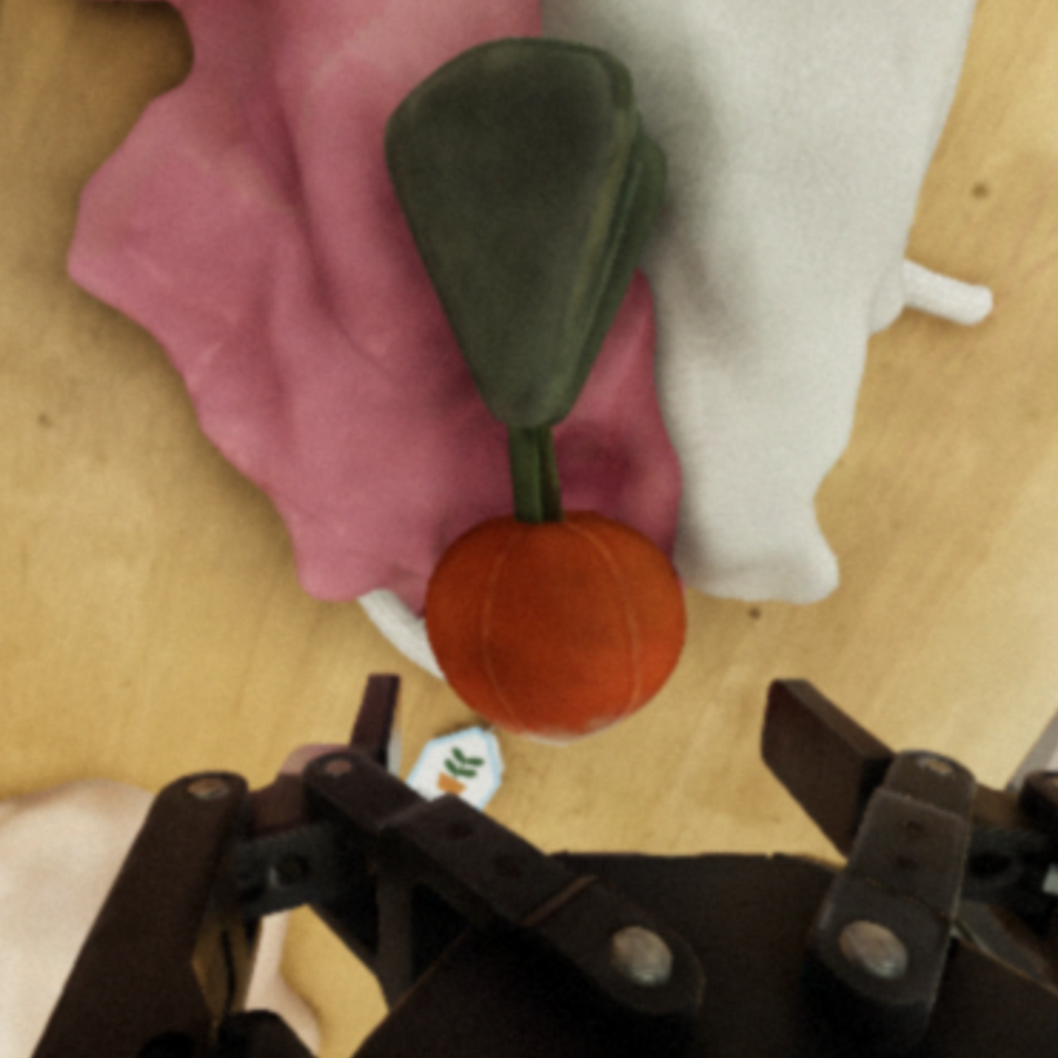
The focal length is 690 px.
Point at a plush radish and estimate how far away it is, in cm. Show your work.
Pixel: (540, 195)
Edge pixels: (522, 37), (547, 743)
Size in pixels = √((547 − 522)² + (743 − 37)²) = 706 px
Real size ≈ 17.0 cm
Depth = focal length × real size ÷ size in pixels = 690 × 17.0 ÷ 706 = 16.6 cm
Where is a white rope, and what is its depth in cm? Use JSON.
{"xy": [973, 306], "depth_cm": 23.3}
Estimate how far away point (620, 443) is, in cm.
21.7
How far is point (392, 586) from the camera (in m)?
0.250
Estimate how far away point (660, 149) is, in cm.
16.5
